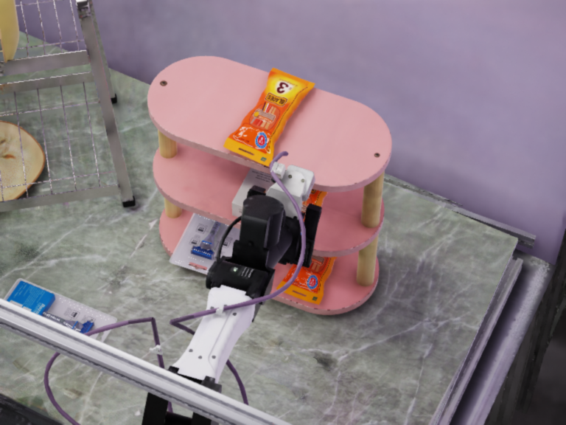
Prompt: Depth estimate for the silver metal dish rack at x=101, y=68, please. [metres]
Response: ~2.49 m.

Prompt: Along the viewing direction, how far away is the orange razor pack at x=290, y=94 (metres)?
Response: ~2.39 m.

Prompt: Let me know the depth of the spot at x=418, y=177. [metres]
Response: ~2.77 m.

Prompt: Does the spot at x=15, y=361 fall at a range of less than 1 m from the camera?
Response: Nope.

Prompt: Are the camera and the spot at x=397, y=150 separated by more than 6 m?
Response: Nope.

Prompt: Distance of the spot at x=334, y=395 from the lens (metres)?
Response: ~2.50 m.

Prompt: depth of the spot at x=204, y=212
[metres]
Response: ~2.49 m.

